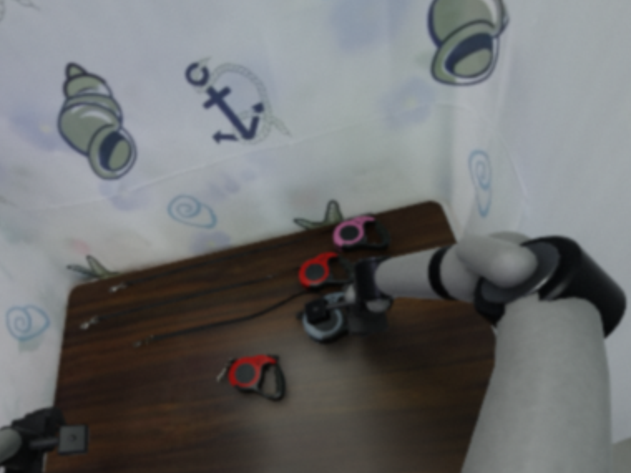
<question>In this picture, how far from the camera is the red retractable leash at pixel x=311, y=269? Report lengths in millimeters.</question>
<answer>996 millimetres.</answer>
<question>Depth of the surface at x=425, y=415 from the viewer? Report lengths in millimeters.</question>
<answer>819 millimetres.</answer>
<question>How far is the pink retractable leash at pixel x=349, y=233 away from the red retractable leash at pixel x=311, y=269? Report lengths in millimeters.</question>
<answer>127 millimetres.</answer>
